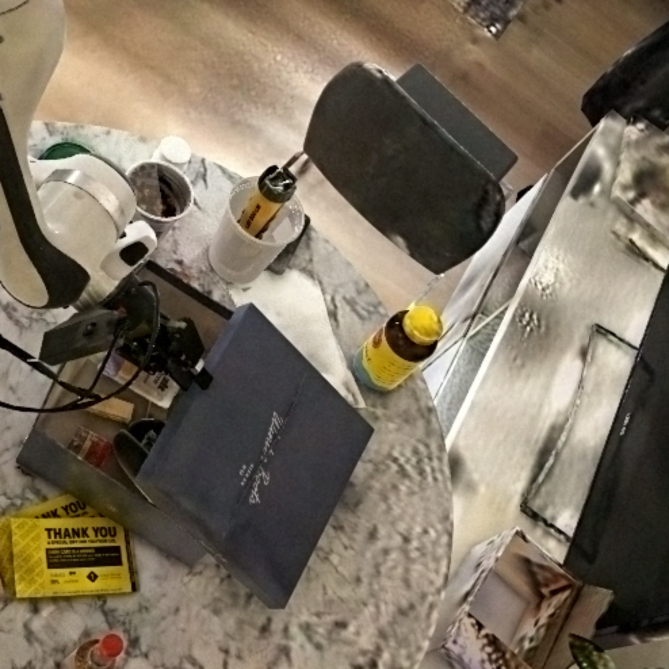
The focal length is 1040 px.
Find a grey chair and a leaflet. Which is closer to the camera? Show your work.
Grey chair: pixel (421, 178), depth ≈ 191.1 cm
Leaflet: pixel (73, 507), depth ≈ 135.4 cm
Comparison: 135.4 < 191.1
Answer: leaflet
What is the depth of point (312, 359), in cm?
158.2
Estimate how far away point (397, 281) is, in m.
2.701
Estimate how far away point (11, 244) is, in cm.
101.8
